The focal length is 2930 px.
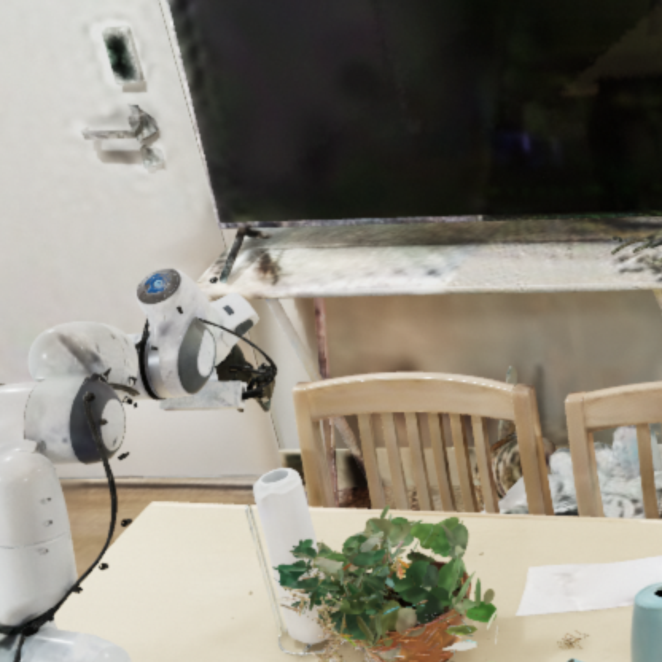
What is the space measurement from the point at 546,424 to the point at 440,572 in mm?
1895

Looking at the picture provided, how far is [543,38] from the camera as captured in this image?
5.630 m

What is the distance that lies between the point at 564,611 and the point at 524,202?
145.3 cm

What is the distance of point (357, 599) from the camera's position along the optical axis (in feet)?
14.299

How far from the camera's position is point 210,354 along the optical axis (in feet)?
13.881

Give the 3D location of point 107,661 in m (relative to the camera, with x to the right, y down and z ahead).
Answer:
(-0.290, 0.429, 3.803)

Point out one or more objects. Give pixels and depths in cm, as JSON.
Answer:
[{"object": "white paper sheet", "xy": [600, 578], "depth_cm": 458.8}, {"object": "potted plant", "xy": [404, 611], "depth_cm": 439.6}]

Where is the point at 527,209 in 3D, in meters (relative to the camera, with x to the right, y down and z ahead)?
(0.390, -0.241, 5.807)

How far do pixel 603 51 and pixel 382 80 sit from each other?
0.481 metres

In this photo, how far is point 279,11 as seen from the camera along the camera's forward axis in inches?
230.59

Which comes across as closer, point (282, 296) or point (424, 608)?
point (424, 608)

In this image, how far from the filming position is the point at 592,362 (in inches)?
245.75

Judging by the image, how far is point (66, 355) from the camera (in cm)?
388.7

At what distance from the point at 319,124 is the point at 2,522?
228.3 centimetres

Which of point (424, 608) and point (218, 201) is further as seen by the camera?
point (218, 201)

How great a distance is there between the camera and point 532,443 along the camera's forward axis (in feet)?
16.489

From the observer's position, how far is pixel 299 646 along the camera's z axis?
461.8cm

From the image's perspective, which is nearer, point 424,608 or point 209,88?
point 424,608
